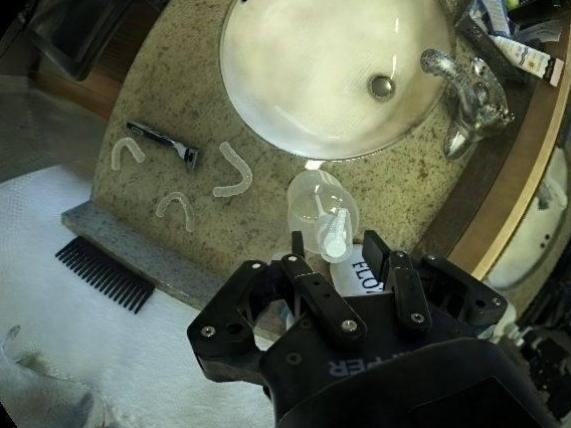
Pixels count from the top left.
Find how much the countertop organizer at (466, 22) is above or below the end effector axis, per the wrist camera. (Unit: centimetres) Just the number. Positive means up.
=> +27.9
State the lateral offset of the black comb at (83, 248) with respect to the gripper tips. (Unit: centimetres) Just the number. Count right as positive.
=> -33.2
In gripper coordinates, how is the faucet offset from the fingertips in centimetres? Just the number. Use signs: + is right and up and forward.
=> [+23.5, +12.9, +9.8]
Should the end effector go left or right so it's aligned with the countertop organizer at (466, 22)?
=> right
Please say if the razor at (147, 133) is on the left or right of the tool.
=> left
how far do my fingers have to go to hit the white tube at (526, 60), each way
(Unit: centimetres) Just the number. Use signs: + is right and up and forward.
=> [+32.5, +23.5, +9.2]
